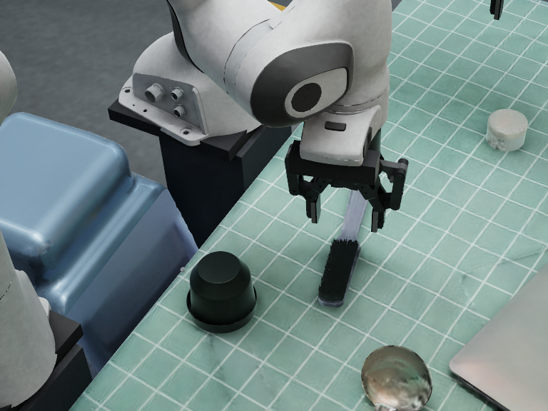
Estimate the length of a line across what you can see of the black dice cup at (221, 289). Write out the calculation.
True size ≈ 8.5 cm
Edge pixels: (219, 251), (224, 325)
Apparent size = √((224 - 219)² + (325 - 251)²) = 74 px
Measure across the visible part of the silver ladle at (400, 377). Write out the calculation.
True size ≈ 7.6 cm
Edge pixels: (361, 377), (431, 377)
Apparent size = 431 - 361 = 70 px
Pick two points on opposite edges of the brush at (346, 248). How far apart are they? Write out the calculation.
True size ≈ 3.7 cm
Edge pixels: (331, 244), (360, 253)
Apparent size = √((360 - 331)² + (253 - 244)²) = 30 px
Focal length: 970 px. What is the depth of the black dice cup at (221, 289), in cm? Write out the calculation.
Distance = focal length · true size / apparent size = 970 · 8.5 / 74 = 111.4 cm
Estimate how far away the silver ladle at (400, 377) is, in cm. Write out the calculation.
Distance = focal length · true size / apparent size = 970 · 7.6 / 70 = 105.3 cm
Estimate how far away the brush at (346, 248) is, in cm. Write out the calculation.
Distance = focal length · true size / apparent size = 970 · 3.7 / 30 = 119.6 cm
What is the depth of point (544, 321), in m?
1.099
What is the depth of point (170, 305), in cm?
115.7
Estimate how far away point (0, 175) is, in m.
1.286
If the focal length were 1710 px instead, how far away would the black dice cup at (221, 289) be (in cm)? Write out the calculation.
Distance = focal length · true size / apparent size = 1710 · 8.5 / 74 = 196.4 cm
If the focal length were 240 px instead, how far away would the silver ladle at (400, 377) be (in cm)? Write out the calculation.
Distance = focal length · true size / apparent size = 240 · 7.6 / 70 = 26.1 cm
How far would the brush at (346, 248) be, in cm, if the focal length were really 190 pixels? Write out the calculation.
Distance = focal length · true size / apparent size = 190 · 3.7 / 30 = 23.4 cm
